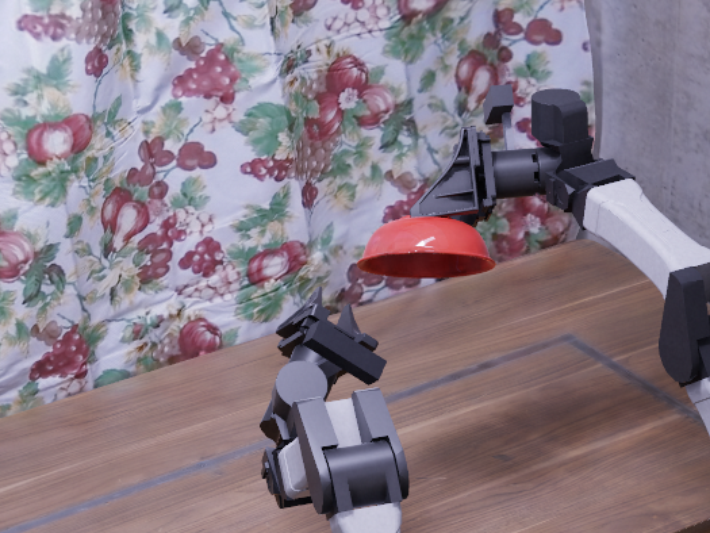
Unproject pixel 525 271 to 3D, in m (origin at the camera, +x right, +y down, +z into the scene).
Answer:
(0.256, 0.007, 3.468)

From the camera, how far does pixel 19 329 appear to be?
306.4cm

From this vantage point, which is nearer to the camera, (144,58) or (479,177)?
(479,177)

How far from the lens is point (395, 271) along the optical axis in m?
2.773

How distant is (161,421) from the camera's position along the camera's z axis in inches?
121.62

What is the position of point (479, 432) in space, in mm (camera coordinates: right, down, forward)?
(163, 217, 3037)

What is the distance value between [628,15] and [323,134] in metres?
0.489

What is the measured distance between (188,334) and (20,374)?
269 mm

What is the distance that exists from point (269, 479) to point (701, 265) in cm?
52.8

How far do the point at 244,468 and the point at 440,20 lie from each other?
0.728 m

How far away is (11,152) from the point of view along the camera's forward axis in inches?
117.59

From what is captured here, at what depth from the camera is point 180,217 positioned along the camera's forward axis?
10.456 ft

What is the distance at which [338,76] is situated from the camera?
127.24 inches

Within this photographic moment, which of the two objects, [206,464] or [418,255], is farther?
[206,464]

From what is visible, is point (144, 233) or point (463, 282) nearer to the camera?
point (144, 233)

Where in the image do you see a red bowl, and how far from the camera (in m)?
[459, 252], 2.638 m

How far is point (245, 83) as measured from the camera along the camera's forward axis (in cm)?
313.2

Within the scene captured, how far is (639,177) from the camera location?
11.282ft
